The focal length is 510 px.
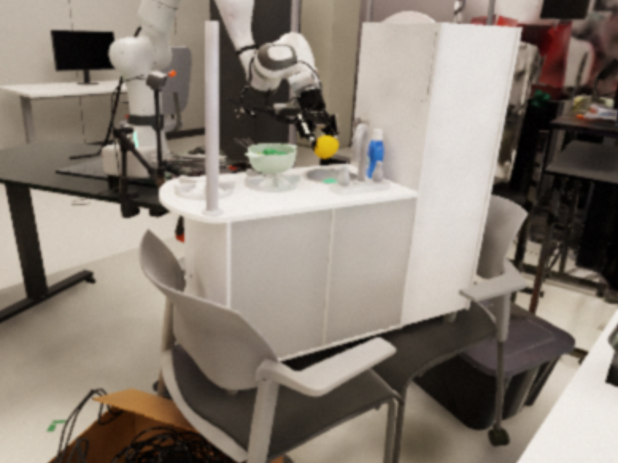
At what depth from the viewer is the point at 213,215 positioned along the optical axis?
39.11 inches

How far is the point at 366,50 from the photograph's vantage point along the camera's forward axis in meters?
1.330

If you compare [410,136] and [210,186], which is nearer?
[210,186]

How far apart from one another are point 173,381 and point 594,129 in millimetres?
1644

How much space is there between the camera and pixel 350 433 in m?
1.702

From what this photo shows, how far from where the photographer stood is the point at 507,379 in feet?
5.411

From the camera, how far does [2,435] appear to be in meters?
1.597

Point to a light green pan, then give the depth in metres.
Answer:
(256, 159), 1.191 metres

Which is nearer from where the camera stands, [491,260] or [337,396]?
[337,396]

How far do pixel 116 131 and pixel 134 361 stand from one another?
1014mm

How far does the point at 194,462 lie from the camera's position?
1.185 metres

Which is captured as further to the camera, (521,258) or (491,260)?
(521,258)

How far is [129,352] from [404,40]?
1585 mm

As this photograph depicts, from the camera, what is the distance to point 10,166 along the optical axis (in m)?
1.889

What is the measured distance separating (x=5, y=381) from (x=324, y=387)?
59.29 inches

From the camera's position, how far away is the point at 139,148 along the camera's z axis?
1523mm

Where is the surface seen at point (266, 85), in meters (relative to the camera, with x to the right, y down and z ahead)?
(-0.124, -0.418, 1.437)

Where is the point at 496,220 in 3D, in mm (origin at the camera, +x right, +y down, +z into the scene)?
(537, -33, 1489)
